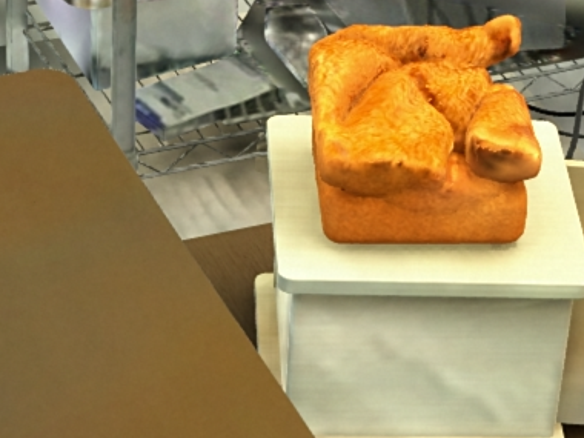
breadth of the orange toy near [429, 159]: 10.6 cm
